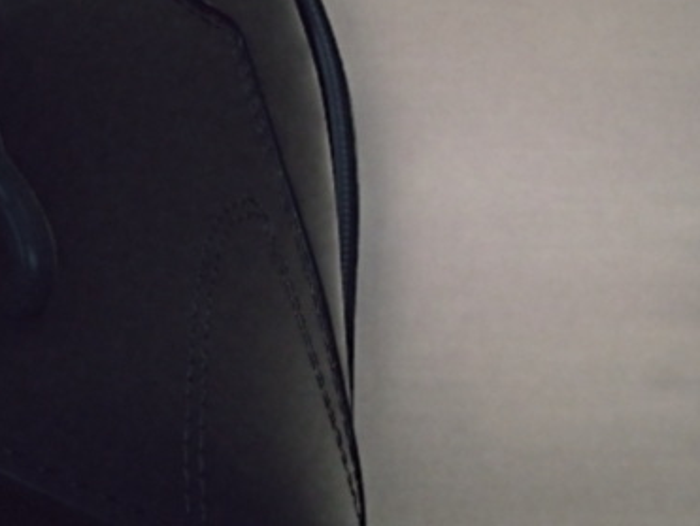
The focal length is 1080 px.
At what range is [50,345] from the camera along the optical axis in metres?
0.089

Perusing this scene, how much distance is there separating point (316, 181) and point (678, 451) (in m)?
0.097

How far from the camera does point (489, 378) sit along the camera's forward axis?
0.205 meters

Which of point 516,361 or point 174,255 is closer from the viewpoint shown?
point 174,255

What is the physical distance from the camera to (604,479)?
202 millimetres

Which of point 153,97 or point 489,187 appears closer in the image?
point 153,97

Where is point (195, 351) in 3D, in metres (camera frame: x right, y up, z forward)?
(-0.015, -0.008, 0.102)

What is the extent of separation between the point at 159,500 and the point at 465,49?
15.3 centimetres

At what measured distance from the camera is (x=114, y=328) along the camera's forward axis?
3.77 inches

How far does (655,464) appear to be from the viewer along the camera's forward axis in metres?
0.203

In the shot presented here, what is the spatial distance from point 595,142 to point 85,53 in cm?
12.7

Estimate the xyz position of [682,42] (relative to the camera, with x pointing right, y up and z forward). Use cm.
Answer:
(6.9, 4.6, 22.1)

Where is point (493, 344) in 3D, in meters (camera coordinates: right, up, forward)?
(0.028, -0.016, 0.207)

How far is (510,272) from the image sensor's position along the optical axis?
210 millimetres

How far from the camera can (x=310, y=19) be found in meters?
0.181

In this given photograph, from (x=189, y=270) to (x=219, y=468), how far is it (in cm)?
2.6

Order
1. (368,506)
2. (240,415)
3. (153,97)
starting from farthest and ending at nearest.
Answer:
(368,506), (153,97), (240,415)

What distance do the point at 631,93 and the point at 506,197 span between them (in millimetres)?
35

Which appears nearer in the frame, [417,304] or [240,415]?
[240,415]

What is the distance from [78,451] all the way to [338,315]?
65 millimetres

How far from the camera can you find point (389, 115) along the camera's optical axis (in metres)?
0.216

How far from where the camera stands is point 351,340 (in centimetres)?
16.9

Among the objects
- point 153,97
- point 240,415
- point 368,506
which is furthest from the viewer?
point 368,506
